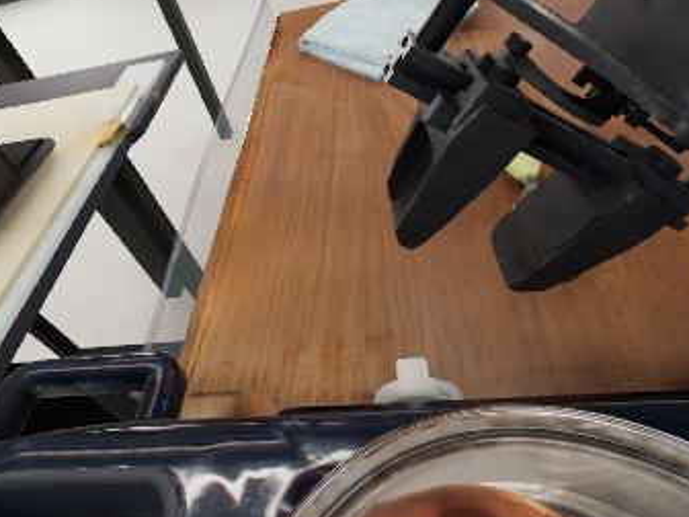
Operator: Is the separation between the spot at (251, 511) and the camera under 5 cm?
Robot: Nope.
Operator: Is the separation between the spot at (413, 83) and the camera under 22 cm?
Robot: Yep.
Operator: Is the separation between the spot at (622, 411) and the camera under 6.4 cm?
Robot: Nope.
